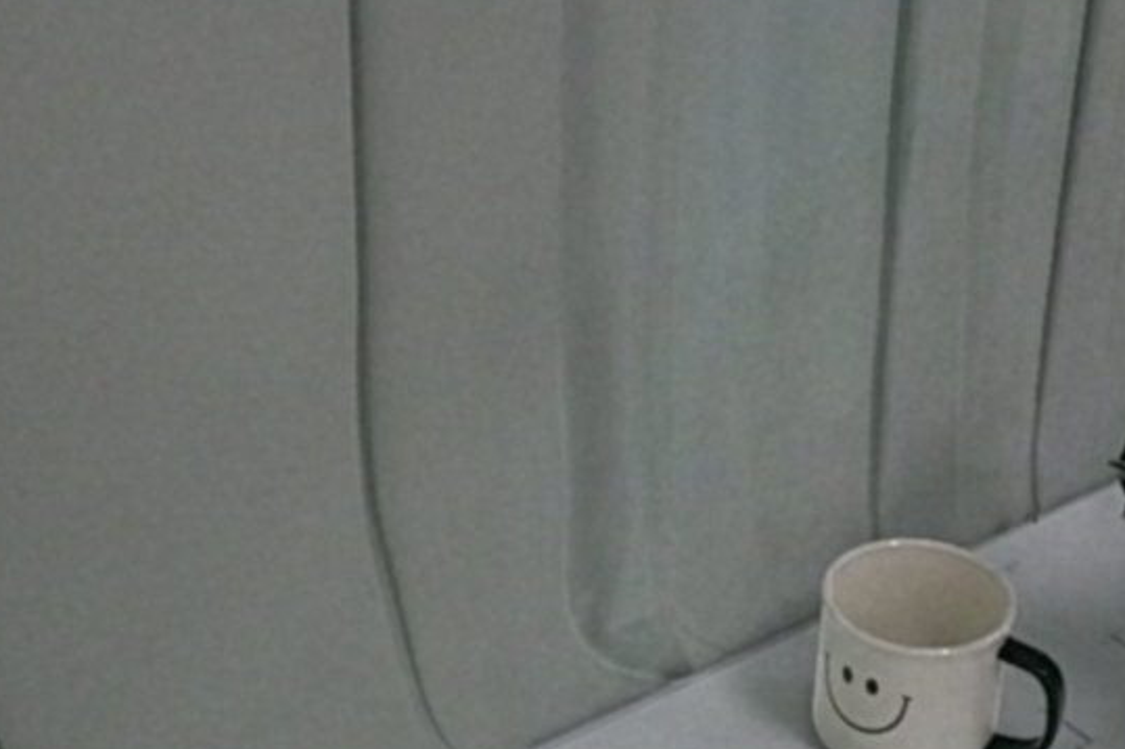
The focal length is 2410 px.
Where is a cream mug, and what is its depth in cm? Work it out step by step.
Pixel: (944, 662)
Endpoints: (817, 661), (1055, 661)
Apparent size = 1055 - 817 = 238 px
Physical size ≈ 11.4 cm
Distance = focal length × physical size / apparent size = 2410 × 11.4 / 238 = 115.4 cm
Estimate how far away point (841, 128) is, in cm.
112.0
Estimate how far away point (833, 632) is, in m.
1.155
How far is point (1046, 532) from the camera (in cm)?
136.4
